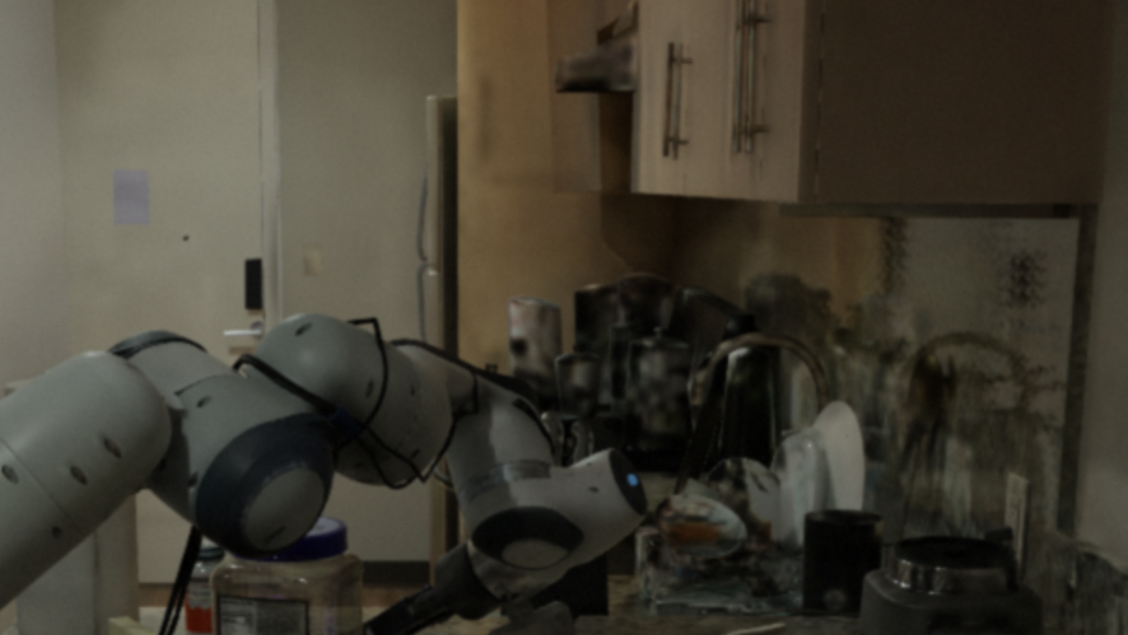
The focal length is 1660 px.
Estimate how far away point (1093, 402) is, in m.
1.80
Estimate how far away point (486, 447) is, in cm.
151.4
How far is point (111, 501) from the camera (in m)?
1.13
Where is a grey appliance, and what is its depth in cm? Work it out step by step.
Position in the image: (962, 624)
Edges: (861, 606), (1043, 606)
Span in the image = 1043 − 861 = 182 px
Physical span ≈ 18.0 cm
Distance = focal length × physical span ÷ span in the image = 1660 × 18.0 ÷ 182 = 164.2 cm
